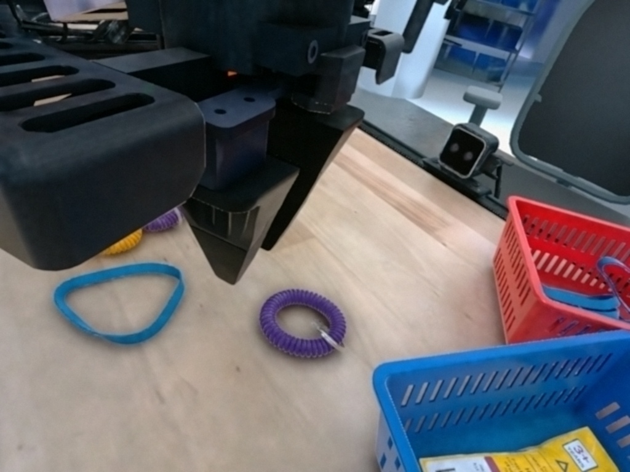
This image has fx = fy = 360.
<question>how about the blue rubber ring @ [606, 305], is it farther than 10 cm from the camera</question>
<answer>Yep.</answer>
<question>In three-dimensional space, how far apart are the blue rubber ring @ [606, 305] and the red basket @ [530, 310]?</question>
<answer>approx 8.5 cm</answer>
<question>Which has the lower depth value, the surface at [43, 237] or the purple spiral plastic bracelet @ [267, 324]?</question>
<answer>Closer: the surface at [43, 237]</answer>
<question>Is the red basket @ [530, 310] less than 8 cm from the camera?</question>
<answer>Nope.</answer>
